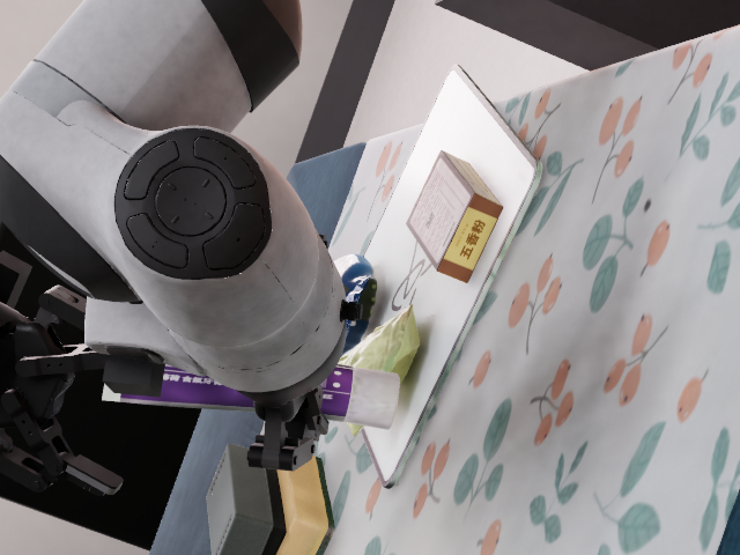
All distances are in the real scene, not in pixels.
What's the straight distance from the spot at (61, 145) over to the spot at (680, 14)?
approximately 0.80 m
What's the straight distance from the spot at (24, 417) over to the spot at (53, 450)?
approximately 0.03 m
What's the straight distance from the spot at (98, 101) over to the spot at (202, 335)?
approximately 0.12 m
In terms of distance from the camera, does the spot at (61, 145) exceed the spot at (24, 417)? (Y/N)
N
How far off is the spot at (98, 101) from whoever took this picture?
approximately 1.14 m
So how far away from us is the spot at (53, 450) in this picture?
approximately 1.70 m
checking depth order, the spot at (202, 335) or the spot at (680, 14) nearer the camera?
the spot at (202, 335)
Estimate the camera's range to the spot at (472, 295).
approximately 1.52 m
